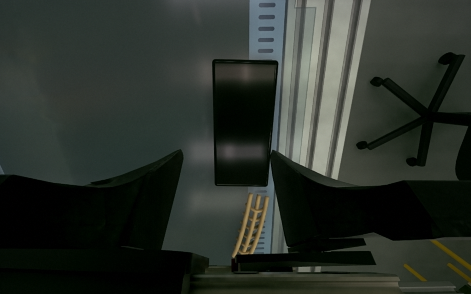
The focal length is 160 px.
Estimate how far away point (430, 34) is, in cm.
83.8
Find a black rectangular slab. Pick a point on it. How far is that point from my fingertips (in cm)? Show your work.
Where the fingertips would meet: pixel (225, 149), depth ≈ 14.4 cm
Black rectangular slab: pixel (235, 132), depth ≈ 19.5 cm
Forward = object depth - fingertip depth = 19.5 - 14.4 = 5.1 cm
Right of the fingertips ≈ 0.9 cm
Down from the fingertips ≈ -2.1 cm
Total distance = √(forward² + right² + down²) = √(5.1² + 0.9² + (-2.1)²) = 5.6 cm
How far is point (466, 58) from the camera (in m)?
0.872
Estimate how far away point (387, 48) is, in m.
0.855
